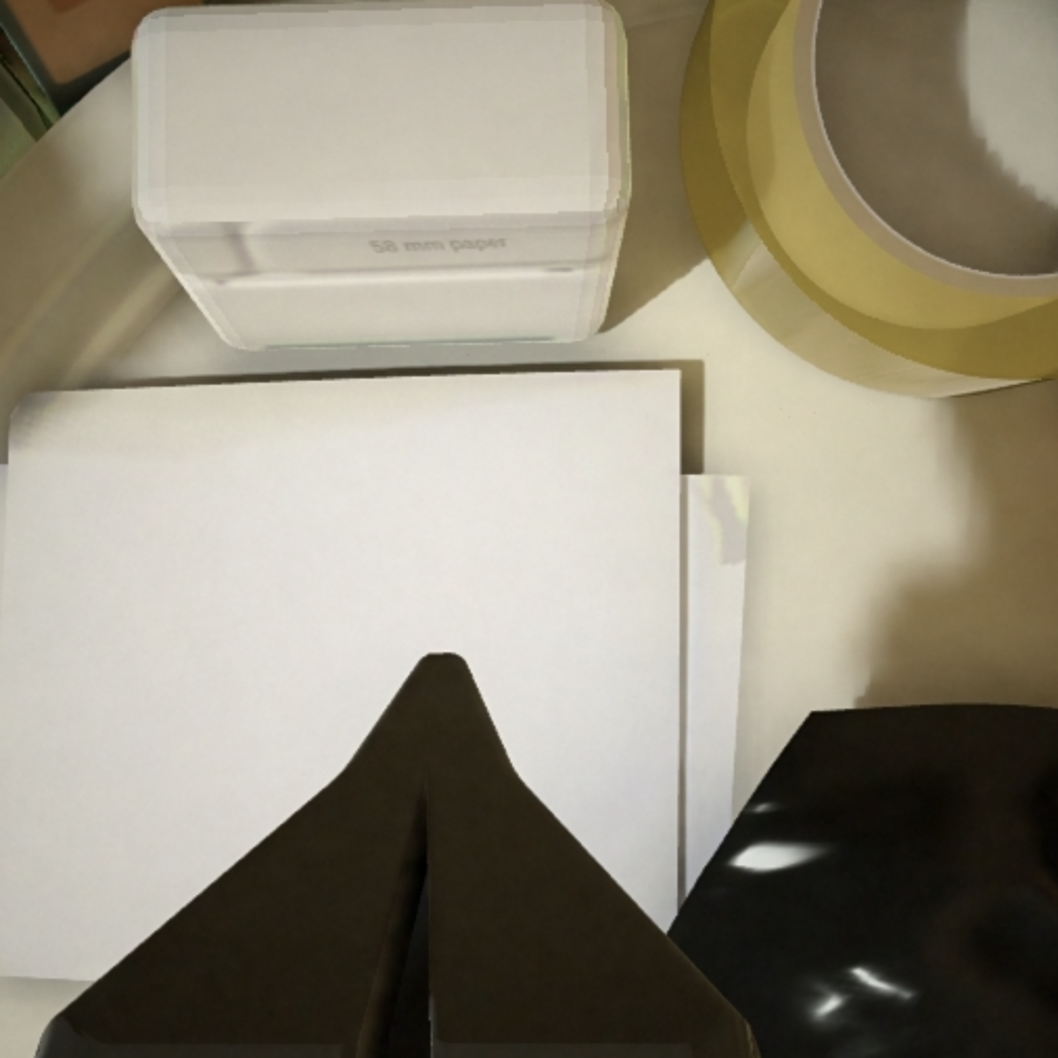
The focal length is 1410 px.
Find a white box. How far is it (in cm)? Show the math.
Location: (519, 208)
Endpoints: (132, 180), (631, 166)
Apparent size = √((631 - 132)² + (180 - 166)²) = 499 px
Actual size ≈ 7.8 cm
Distance = focal length × actual size / apparent size = 1410 × 7.8 / 499 = 22.0 cm
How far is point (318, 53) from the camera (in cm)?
22.0
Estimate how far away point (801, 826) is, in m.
0.243
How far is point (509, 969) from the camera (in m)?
0.091
